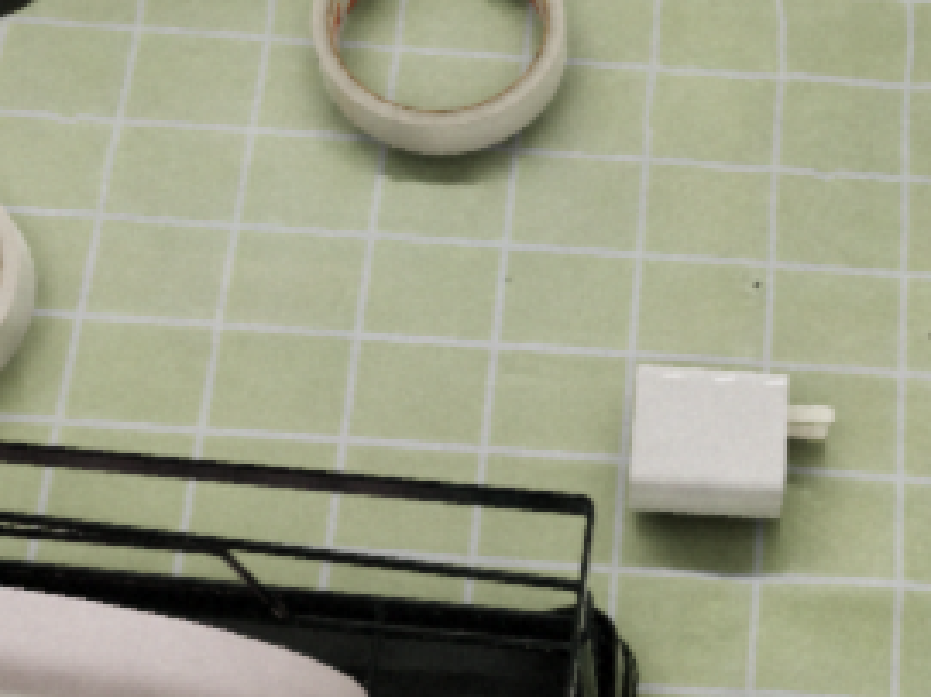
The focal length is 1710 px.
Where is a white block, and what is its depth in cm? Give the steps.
Location: (699, 424)
Endpoints: (727, 514), (736, 371)
Span in the image = √((736 - 727)² + (514 - 371)²) = 143 px
Real span ≈ 4.8 cm
Distance = focal length × real span / span in the image = 1710 × 4.8 / 143 = 57.4 cm
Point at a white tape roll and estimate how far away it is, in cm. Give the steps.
Location: (393, 128)
Endpoints: (313, 34), (566, 34)
Span in the image = 566 - 313 = 253 px
Real span ≈ 9.0 cm
Distance = focal length × real span / span in the image = 1710 × 9.0 / 253 = 60.8 cm
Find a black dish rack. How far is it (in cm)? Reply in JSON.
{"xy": [297, 478], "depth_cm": 43.9}
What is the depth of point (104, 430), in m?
0.575
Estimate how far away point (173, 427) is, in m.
0.577
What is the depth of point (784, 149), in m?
0.627
